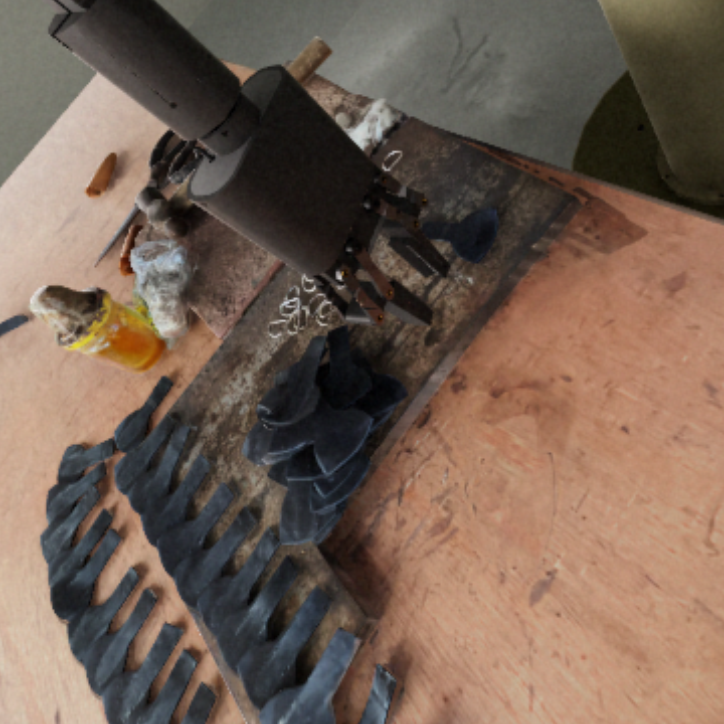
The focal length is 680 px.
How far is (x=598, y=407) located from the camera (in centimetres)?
46.2

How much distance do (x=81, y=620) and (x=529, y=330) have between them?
18.76 inches

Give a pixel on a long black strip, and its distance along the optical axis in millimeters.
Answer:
(9, 324), 1008 millimeters

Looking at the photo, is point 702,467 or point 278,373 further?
point 278,373

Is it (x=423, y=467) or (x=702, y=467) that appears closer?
(x=702, y=467)

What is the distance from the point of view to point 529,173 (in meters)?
0.554

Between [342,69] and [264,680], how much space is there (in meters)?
2.053

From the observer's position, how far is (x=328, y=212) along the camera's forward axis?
425 mm

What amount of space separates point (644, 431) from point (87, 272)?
0.781 meters

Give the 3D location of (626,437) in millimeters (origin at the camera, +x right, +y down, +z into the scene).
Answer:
(175, 49, 443)

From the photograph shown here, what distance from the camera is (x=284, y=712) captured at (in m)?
0.500

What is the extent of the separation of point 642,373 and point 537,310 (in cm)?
9.8

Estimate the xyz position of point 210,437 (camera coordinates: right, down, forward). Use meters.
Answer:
(-0.135, 0.064, 0.662)

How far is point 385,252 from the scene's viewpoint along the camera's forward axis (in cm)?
62.1

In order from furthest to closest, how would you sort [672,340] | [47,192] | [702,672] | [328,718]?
[47,192] → [328,718] → [672,340] → [702,672]

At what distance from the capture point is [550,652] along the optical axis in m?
0.429

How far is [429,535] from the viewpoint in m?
0.506

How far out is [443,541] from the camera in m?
0.498

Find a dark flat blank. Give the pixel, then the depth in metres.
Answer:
(292, 523), 0.558 metres
